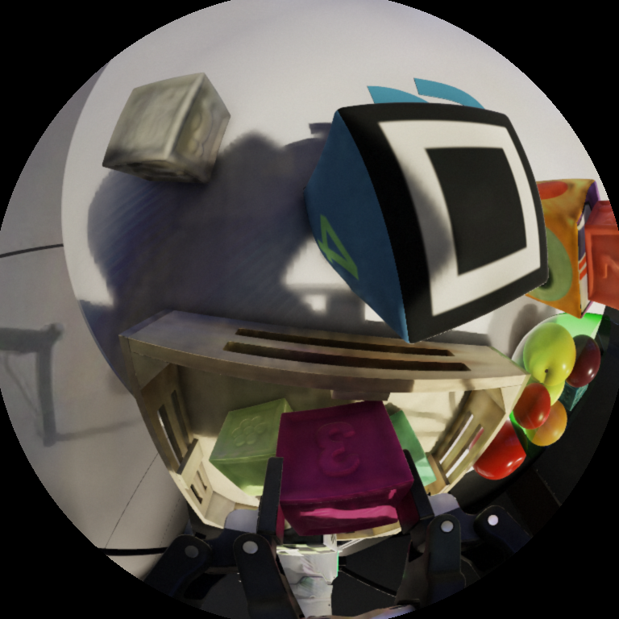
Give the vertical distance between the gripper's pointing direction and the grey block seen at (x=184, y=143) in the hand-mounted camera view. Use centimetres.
15.3 up
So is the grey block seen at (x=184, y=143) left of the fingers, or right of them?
left
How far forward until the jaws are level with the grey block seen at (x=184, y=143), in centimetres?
3.4
